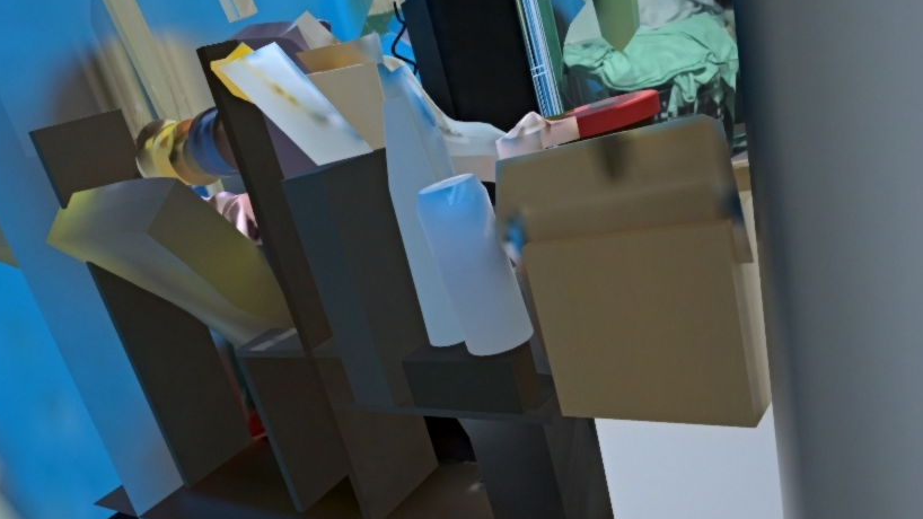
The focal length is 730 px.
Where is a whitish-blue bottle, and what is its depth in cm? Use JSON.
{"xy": [475, 289], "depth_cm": 86.3}
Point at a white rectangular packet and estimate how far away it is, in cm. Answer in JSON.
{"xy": [255, 79], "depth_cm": 92.0}
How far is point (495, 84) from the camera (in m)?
1.277
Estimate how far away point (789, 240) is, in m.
0.662
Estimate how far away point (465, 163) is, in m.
1.039
